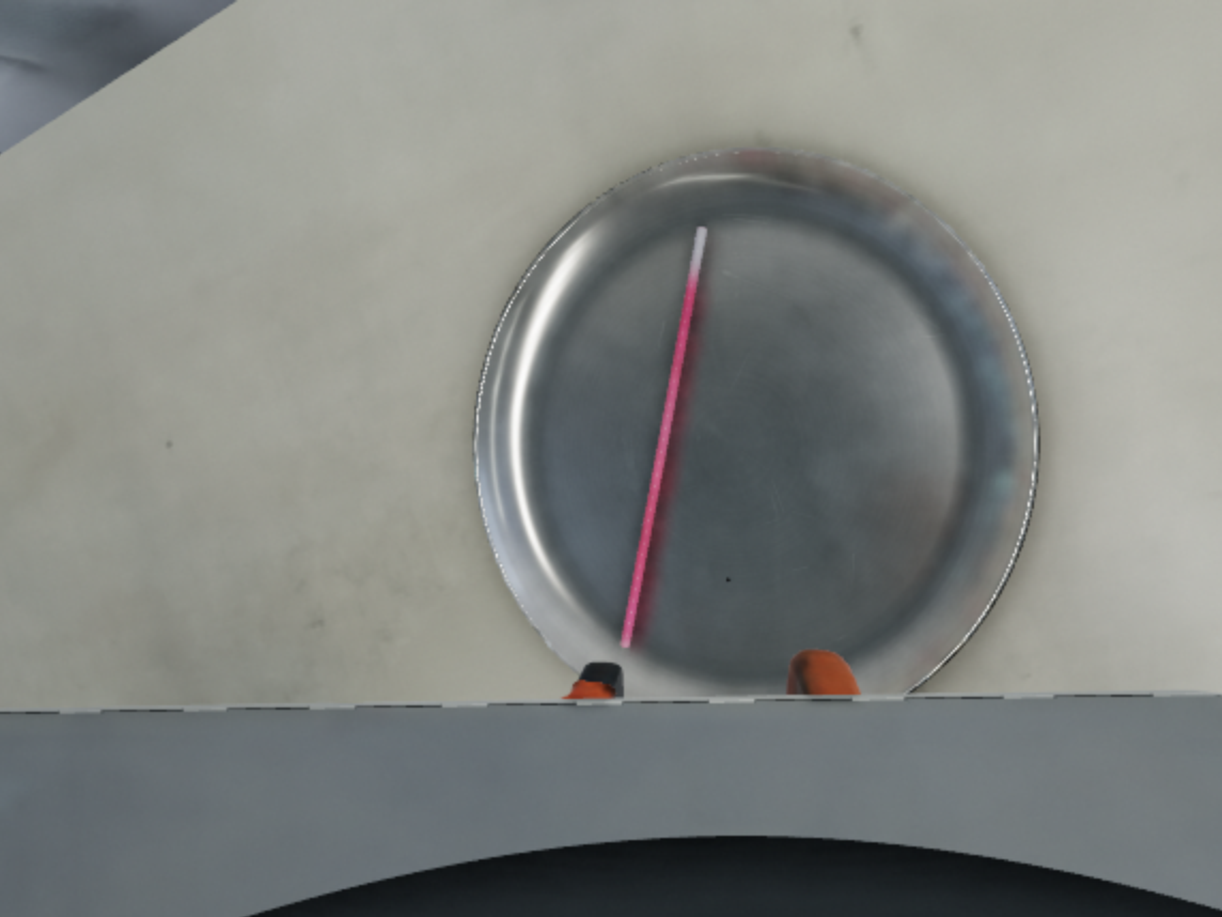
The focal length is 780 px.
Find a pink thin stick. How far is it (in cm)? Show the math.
Location: (671, 398)
Endpoints: (624, 647), (702, 226)
Apparent size = sqrt((702 - 624)^2 + (647 - 226)^2) = 428 px
True size ≈ 20.0 cm
Distance = focal length * true size / apparent size = 780 * 20.0 / 428 = 36.4 cm
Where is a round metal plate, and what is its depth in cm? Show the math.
Location: (864, 456)
Endpoints: (474, 426), (1037, 417)
Apparent size = sqrt((1037 - 474)^2 + (426 - 417)^2) = 563 px
True size ≈ 26.1 cm
Distance = focal length * true size / apparent size = 780 * 26.1 / 563 = 36.2 cm
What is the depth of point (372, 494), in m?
0.433
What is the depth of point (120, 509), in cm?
50.0
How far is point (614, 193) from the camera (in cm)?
36.1
